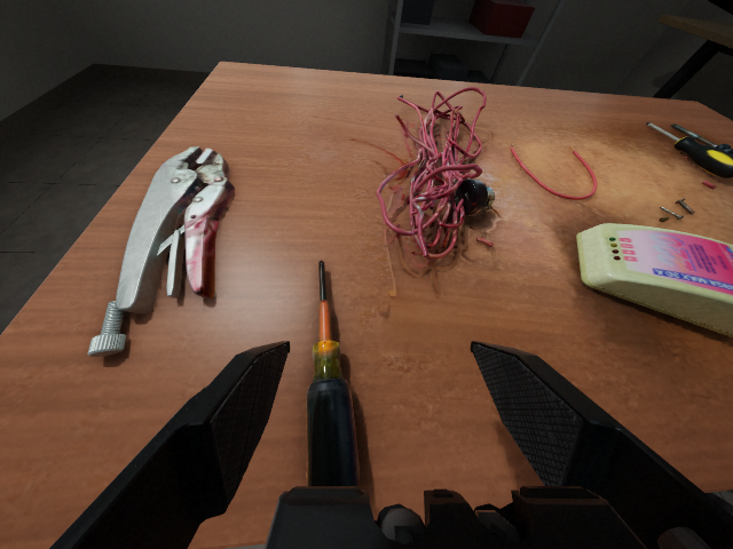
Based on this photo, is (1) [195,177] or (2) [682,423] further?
(1) [195,177]

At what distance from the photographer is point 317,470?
103 millimetres

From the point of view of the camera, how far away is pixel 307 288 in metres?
0.179

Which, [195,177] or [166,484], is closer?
[166,484]

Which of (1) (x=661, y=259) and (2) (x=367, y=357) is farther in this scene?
(1) (x=661, y=259)

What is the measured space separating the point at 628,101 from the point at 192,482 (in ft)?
2.683

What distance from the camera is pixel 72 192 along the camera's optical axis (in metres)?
1.182

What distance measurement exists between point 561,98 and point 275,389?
670 mm

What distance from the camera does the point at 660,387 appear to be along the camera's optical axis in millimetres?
161

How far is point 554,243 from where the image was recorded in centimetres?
22.9

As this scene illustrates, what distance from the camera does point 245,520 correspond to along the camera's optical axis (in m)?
0.110

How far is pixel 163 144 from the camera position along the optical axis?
261mm

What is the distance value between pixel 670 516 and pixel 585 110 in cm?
62.5

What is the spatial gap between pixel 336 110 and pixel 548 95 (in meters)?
0.430

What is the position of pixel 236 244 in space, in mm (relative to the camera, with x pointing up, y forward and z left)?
(26, 196, 113)

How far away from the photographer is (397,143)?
30.4 cm

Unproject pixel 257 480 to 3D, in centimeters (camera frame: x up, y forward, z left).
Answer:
(-10.8, 11.8, 5.7)
